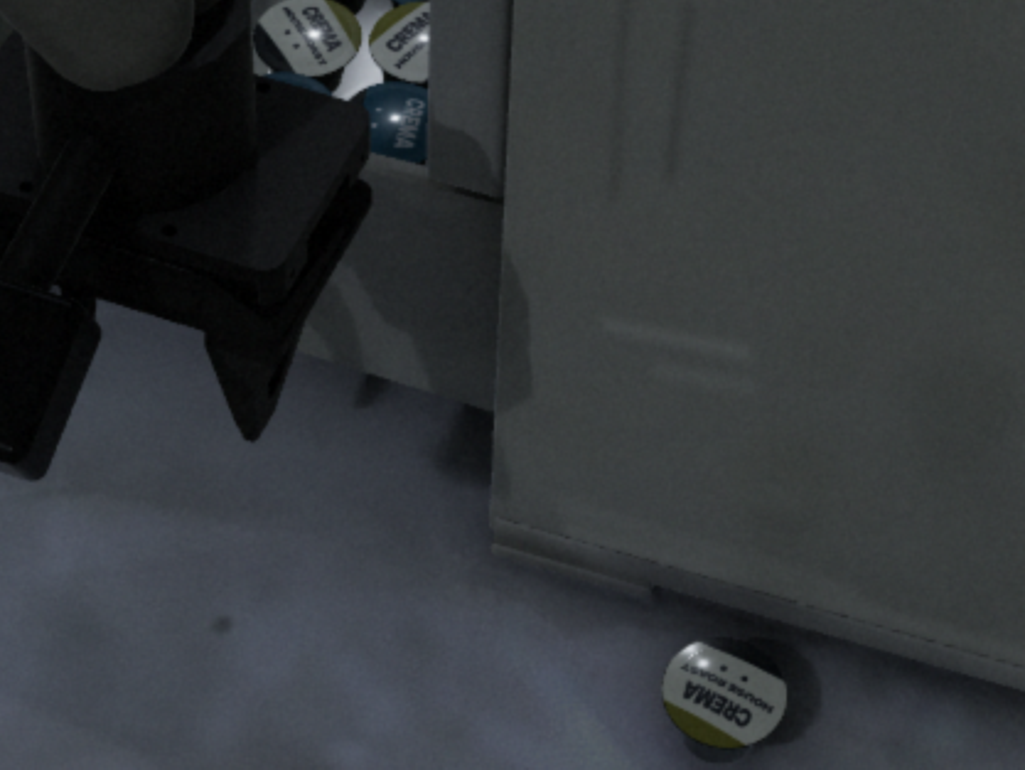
Operator: Would the capsule near (738, 690) go between two walls 6 centimetres apart? (Y/N)
Robot: Y
Operator: How far is the capsule near (738, 690) from me, looking through this camera? No need to be exact. Use a full sentence.
Robot: The range from the camera to the capsule near (738, 690) is 90 centimetres.
